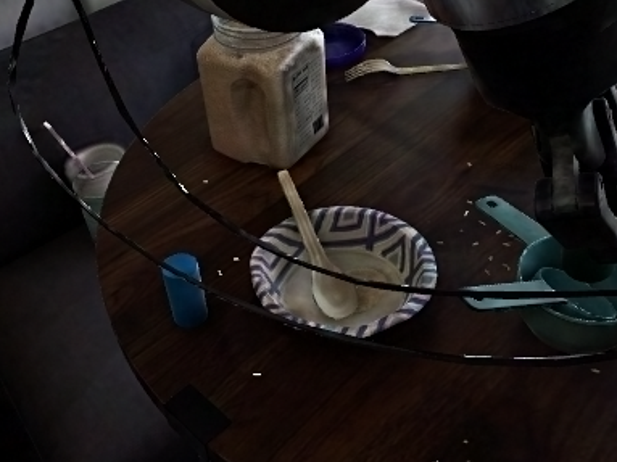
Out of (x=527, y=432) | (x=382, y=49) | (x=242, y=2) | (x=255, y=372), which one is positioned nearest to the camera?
(x=242, y=2)

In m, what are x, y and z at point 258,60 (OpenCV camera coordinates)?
(-0.047, -0.160, 0.703)

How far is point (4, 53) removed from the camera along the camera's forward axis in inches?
66.66

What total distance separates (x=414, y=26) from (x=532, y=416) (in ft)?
1.931

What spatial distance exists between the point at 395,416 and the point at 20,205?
1374 millimetres

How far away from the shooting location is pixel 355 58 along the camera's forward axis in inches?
36.77

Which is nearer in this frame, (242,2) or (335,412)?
(242,2)

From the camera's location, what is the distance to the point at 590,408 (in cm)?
55.5

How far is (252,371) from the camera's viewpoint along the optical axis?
0.589 meters

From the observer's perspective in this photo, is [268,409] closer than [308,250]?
Yes

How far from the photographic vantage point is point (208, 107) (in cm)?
76.6

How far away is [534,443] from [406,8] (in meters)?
0.642

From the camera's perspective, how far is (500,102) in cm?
36.1

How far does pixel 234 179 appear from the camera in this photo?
77.4 cm

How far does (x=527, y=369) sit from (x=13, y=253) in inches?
57.23

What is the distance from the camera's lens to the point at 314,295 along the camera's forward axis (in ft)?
2.050

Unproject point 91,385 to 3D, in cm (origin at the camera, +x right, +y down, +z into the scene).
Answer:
(-43.4, 31.0, 146.4)

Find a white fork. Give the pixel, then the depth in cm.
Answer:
(380, 66), 89.6 cm
